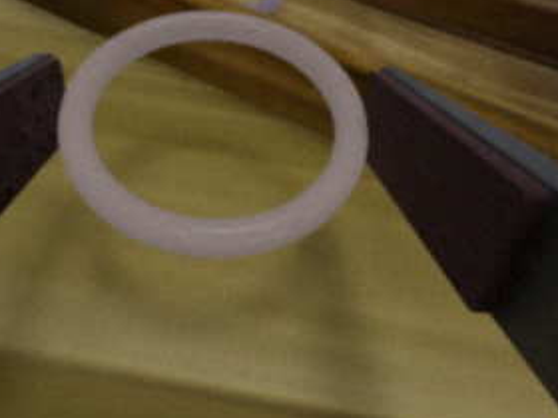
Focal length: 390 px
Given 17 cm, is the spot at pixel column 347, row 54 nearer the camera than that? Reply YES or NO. YES
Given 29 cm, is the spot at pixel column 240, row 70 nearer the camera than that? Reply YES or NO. YES
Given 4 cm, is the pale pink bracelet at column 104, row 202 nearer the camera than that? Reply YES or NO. NO
